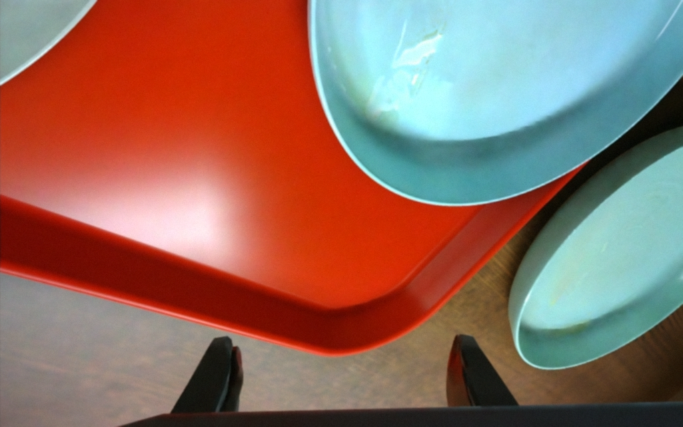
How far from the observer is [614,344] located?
43.5 cm

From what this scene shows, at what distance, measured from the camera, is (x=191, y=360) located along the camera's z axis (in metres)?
0.283

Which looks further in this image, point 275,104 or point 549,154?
point 549,154

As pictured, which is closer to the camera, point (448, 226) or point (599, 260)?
point (448, 226)

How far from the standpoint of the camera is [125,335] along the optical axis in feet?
0.835

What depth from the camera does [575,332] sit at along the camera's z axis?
432 mm

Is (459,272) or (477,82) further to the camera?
(459,272)

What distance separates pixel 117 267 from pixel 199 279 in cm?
3.5

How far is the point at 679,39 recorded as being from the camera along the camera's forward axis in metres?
0.261

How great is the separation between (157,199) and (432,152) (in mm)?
109

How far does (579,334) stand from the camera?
43.4 centimetres

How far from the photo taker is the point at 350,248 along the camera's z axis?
0.909 feet

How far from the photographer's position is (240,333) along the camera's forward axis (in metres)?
0.255

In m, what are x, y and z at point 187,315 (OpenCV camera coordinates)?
(-0.058, 0.039, 0.236)

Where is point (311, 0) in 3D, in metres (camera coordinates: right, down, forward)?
(-0.008, -0.057, 0.169)

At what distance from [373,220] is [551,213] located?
11.7 cm

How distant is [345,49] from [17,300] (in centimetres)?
14.4

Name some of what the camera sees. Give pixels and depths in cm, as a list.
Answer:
- pale green plate (631, 221): 37.1 cm
